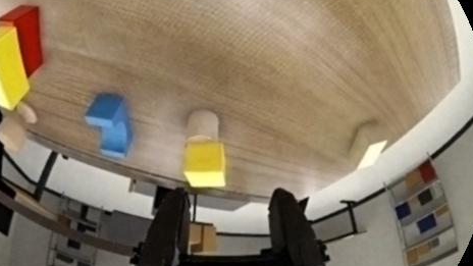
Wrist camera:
1. Camera view: the wooden egg cup at <14, 131> left or right of the gripper? Return JSON.
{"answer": "left"}
2. The wooden cylinder, relative to the gripper: left side or right side? Return JSON.
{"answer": "left"}
3. Can you tell which is nearer the fingertips, the yellow block at <199, 156> or the wooden block at <374, 138>? Return JSON.
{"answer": "yellow block"}
4. Project the fingertip-to-wooden egg cup at <14, 131> vector onto the approach axis: how long is it, in millimetres? Return JSON.
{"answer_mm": 33}
5. Would you say the yellow rectangular block at <18, 90> is left or right of the gripper? Return JSON.
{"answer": "left"}
6. Is 300 mm more than the distance from the fingertips to the blue arch at <106, 113>? Return JSON.
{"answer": true}
